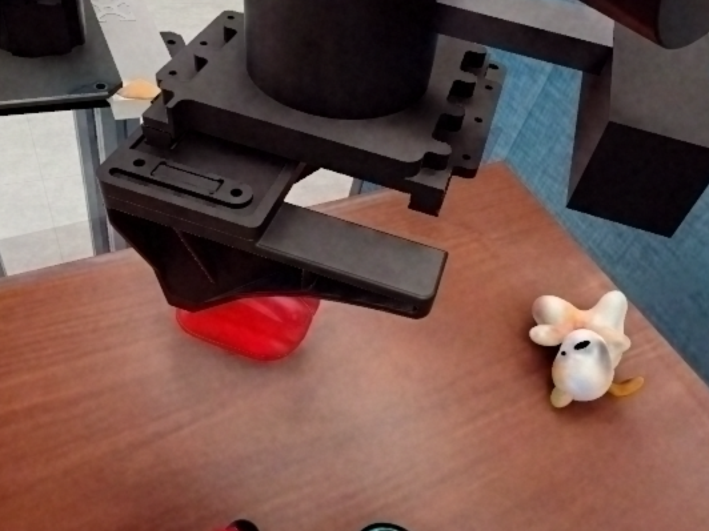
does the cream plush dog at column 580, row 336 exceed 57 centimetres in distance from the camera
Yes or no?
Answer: no
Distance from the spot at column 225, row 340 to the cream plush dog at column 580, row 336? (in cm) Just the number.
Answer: 17.8
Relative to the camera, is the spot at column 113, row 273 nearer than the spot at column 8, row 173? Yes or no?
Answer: yes
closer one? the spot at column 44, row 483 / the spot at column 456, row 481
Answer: spot at column 44, row 483
